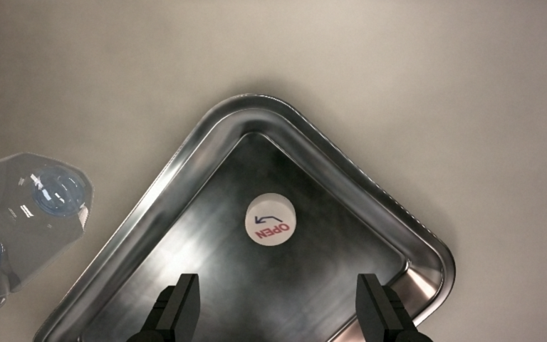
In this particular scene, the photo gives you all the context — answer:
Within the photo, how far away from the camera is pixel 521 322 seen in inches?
9.77

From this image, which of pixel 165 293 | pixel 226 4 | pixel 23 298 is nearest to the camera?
pixel 165 293

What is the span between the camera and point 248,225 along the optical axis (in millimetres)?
211

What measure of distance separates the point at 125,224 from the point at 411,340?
6.42 inches

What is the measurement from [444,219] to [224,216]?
0.474 feet

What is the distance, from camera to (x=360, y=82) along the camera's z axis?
20.1 centimetres

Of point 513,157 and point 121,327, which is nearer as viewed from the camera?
point 513,157

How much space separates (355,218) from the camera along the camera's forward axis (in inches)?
8.81

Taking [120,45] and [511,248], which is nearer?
[120,45]

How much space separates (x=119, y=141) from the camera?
21.1cm

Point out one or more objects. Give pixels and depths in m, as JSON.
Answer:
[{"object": "white bottle cap", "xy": [270, 210], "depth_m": 0.208}]

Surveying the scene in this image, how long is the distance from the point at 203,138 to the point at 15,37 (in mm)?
123

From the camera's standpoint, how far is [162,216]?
0.698 ft

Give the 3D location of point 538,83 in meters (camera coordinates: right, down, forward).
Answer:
(0.156, -0.051, 0.201)

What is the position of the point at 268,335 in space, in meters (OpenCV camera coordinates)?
(-0.004, 0.121, 0.250)

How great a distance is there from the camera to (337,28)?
0.632ft

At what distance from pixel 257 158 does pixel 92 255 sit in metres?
0.13

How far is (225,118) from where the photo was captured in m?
0.18
